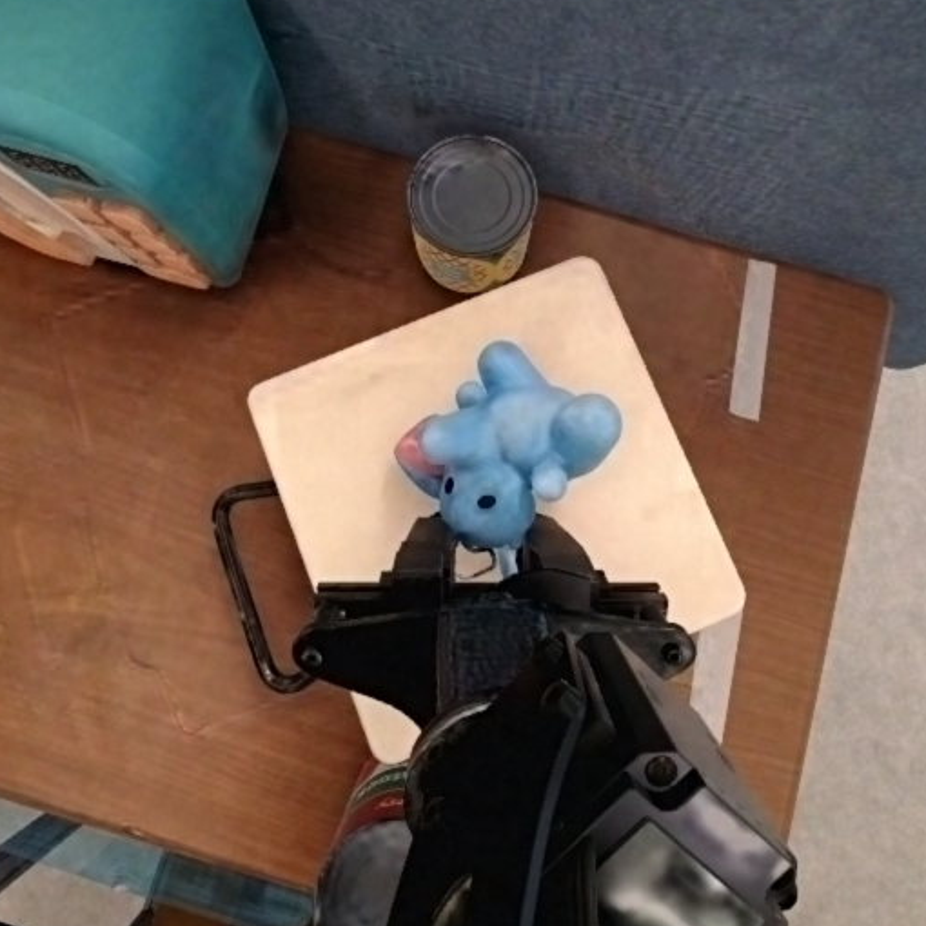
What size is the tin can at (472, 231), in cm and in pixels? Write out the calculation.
Physical size: about 8.0 cm
Endpoints: (472, 134), (472, 294)
Size in the image = 294 - 134 = 160 px
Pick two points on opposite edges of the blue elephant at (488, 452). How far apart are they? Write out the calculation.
Physical size: about 4.1 cm
Endpoints: (442, 416), (551, 502)
Size in the image = sqrt((551 - 442)^2 + (502 - 416)^2) = 139 px
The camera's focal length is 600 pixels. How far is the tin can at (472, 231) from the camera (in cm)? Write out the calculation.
Depth = focal length * physical size / size in the image = 600 * 8.0 / 160 = 30.0 cm
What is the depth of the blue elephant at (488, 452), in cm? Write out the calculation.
Depth = focal length * physical size / size in the image = 600 * 4.1 / 139 = 17.7 cm
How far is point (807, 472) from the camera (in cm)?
33.1
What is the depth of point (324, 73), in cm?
30.7
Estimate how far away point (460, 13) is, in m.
0.245
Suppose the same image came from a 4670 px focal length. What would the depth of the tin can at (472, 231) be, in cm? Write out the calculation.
Depth = focal length * physical size / size in the image = 4670 * 8.0 / 160 = 233.5 cm
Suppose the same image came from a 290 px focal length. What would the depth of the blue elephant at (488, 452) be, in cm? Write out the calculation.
Depth = focal length * physical size / size in the image = 290 * 4.1 / 139 = 8.6 cm
